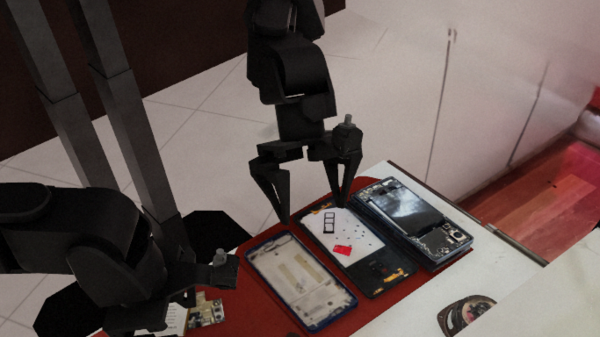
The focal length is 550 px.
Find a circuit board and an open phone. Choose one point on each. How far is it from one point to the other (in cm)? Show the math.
Circuit board: at (208, 311), depth ~ 69.3 cm
Open phone: at (445, 238), depth ~ 71.9 cm
Difference in the image plane ~ 32.3 cm
Depth difference = 71.9 - 69.3 = 2.6 cm
Straight-line distance = sqrt(difference in the image plane**2 + depth difference**2) = sqrt(32.3**2 + 2.6**2) = 32.4 cm
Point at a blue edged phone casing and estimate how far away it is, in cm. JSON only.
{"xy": [282, 271], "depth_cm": 72.3}
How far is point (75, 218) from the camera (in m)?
0.469
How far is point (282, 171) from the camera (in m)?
0.633
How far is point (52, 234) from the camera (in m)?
0.460
